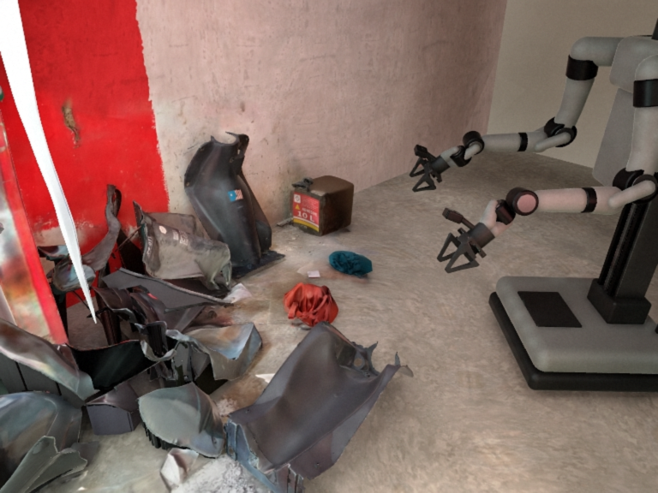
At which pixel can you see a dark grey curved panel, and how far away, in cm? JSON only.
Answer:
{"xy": [211, 196], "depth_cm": 217.4}

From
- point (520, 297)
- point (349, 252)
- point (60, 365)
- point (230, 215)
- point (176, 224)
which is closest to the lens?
point (60, 365)

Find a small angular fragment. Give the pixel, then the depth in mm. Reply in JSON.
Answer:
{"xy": [180, 459], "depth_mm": 1354}

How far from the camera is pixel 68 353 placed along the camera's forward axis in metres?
1.50

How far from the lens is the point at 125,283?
1758mm

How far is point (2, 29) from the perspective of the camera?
1084mm

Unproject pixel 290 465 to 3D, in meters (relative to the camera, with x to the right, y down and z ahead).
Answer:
(-0.095, 0.536, 1.234)

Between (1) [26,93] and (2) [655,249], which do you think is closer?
(1) [26,93]

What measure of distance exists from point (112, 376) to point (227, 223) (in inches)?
36.72

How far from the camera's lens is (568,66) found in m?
1.53

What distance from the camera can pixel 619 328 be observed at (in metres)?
1.66

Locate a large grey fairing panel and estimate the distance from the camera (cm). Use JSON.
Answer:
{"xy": [289, 445], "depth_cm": 139.0}

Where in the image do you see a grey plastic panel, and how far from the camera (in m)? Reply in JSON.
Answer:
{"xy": [192, 257], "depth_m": 1.955}

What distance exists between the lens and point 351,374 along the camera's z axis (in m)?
1.60

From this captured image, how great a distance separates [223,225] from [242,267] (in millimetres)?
206

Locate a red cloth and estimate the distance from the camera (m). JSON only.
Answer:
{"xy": [313, 311], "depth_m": 1.913}

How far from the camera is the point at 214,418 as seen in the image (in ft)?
4.80

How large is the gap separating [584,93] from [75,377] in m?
1.71

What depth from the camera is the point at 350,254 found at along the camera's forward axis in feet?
7.71

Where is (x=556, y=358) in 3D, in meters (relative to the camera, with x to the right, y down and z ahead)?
(0.697, 0.343, 1.545)

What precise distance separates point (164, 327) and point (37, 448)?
43.2 cm

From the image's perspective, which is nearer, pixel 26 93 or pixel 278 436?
pixel 26 93
